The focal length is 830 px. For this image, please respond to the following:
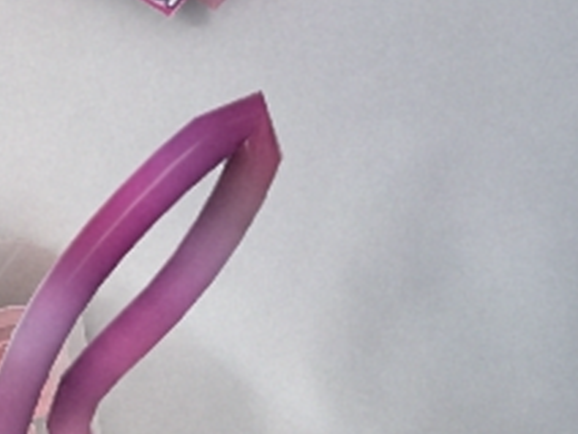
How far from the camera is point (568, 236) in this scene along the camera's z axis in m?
0.30

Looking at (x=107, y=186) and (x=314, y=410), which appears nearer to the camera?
(x=107, y=186)

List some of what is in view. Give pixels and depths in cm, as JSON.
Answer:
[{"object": "wavy purple toy", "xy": [167, 293], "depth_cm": 10.9}]

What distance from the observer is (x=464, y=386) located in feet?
1.06

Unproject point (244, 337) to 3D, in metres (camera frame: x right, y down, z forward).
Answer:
(-0.017, 0.044, 0.314)

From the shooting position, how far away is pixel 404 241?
301 mm

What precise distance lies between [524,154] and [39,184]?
6.45 inches

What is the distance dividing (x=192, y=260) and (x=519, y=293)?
222 mm

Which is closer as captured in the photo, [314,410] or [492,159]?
[492,159]

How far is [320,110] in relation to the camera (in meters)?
0.28

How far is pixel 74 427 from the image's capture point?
11.3 cm

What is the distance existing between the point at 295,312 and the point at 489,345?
6.8cm

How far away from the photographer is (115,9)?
0.876 ft

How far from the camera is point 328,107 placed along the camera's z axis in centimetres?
28.2

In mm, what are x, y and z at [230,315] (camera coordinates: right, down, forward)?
(-22, 36, 311)

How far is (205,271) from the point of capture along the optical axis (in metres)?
0.11

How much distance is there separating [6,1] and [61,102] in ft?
0.13
